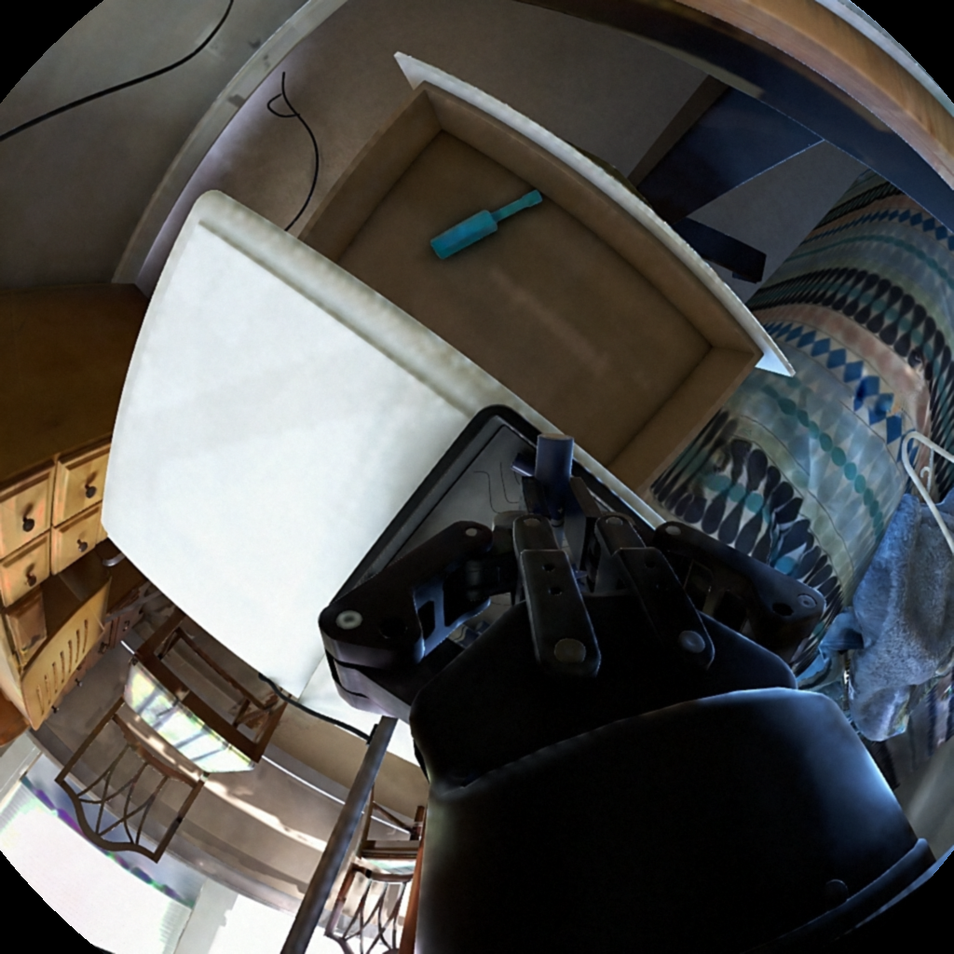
> How far does the hand need to go straight ahead to be even with the white clothes hanger?
(1) 3.6 cm (2) 6.4 cm
(2)
> How far across, left or right, is the white clothes hanger from the jaws?
(1) 42.2 cm right (2) 42.2 cm left
(1)
> Up or down, going by the wrist camera, to point the end effector at the white clothes hanger?
(1) down (2) up
(1)
